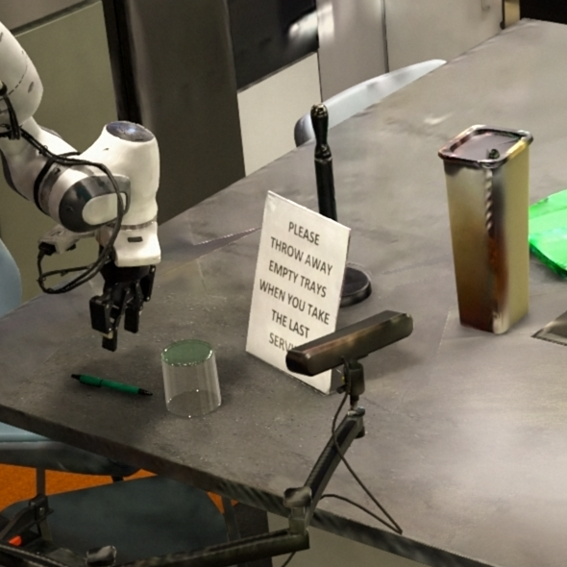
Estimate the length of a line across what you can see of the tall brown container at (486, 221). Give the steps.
True span ≈ 12.2 cm
Edges: (451, 245), (528, 237)
Apparent span = √((528 - 451)² + (245 - 237)²) = 77 px
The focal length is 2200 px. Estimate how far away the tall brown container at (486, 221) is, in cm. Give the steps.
Depth = focal length · true span / apparent span = 2200 · 12.2 / 77 = 348.6 cm
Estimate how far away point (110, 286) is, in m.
3.19
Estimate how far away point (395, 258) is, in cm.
366.9
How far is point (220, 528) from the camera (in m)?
3.66
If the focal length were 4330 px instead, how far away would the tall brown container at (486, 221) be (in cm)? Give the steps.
Depth = focal length · true span / apparent span = 4330 · 12.2 / 77 = 686.1 cm
